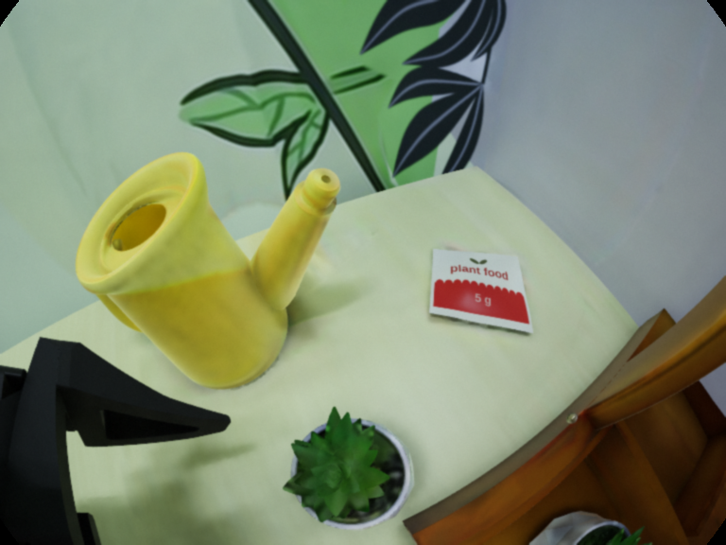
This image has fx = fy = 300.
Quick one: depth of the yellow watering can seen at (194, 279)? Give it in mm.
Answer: Roughly 125 mm.
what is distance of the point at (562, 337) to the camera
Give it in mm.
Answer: Its depth is about 199 mm.
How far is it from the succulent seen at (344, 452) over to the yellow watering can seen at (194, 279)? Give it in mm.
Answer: Estimated: 101 mm.
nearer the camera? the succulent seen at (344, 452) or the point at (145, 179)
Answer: Looks like the succulent seen at (344, 452).
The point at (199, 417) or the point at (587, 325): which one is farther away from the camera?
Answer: Farther: the point at (587, 325)
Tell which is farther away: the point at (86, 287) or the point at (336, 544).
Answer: I'd go with the point at (336, 544).
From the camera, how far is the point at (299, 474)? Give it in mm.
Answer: 110 mm or so.
